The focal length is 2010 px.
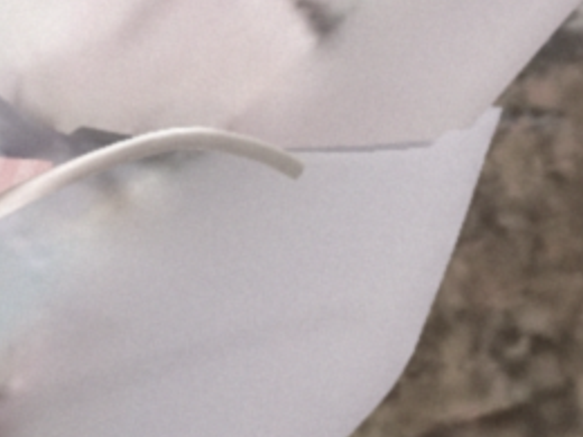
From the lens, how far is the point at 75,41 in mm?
452

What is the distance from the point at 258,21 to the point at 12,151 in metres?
0.067

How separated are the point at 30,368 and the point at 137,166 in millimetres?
57

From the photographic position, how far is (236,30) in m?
0.456

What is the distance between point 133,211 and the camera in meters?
0.425

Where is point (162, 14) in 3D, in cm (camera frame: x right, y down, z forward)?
(-2.9, -4.6, 45.8)

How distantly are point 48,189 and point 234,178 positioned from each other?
0.066m

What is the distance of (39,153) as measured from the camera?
1.416 ft

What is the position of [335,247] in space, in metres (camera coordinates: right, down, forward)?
(0.009, 0.006, 0.420)

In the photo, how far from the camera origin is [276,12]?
18.05 inches

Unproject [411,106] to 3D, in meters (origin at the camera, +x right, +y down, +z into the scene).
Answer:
(0.027, -0.025, 0.447)

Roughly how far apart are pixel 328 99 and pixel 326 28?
0.019 m

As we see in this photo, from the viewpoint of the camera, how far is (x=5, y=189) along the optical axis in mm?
387

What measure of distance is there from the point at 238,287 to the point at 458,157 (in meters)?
0.059

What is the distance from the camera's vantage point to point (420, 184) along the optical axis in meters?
0.431

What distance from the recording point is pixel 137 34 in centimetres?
45.5

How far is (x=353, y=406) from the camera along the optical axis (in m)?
0.396
